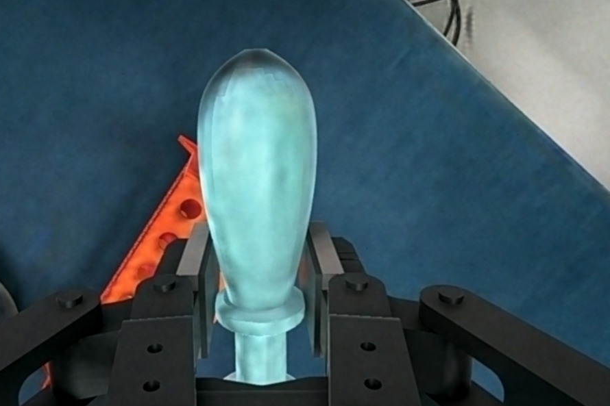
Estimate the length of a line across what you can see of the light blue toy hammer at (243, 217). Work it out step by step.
Physical size ~ 2.6 cm
Edge pixels: (206, 217), (309, 217)
Size in pixels = 309 - 206 = 103 px
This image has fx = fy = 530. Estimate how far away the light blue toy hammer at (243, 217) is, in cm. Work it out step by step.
Depth = focal length * physical size / size in pixels = 530 * 2.6 / 103 = 13.4 cm
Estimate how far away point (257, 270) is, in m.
0.133
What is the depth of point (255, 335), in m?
0.137
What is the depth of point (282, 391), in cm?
8.2
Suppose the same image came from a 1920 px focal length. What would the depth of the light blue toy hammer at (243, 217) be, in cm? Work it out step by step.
Depth = focal length * physical size / size in pixels = 1920 * 2.6 / 103 = 48.5 cm
